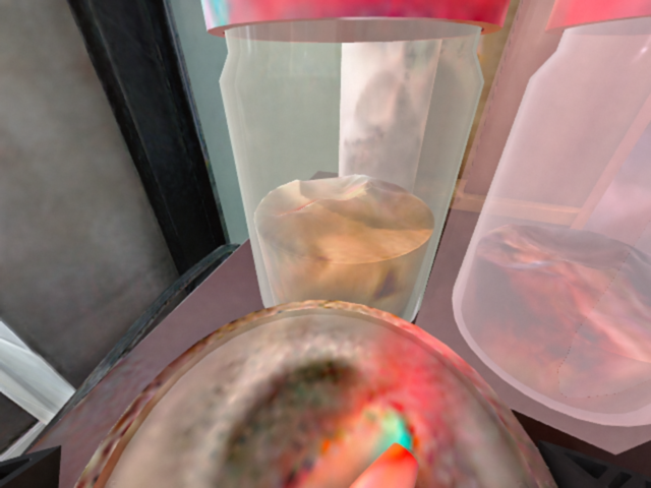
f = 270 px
The camera depth at point 121,224 is 31.6 centimeters.
Looking at point 161,318 and point 82,312, the camera sits closer to point 82,312.
The z-distance from the camera to point 10,337 is 25.8 centimeters.
The distance from the camera to point 290,362 is 6.2 centimeters.
Point 121,62 has a depth from the camera of 26.0 centimeters.
From the look of it, point 58,329 is 27.7 centimeters from the camera.
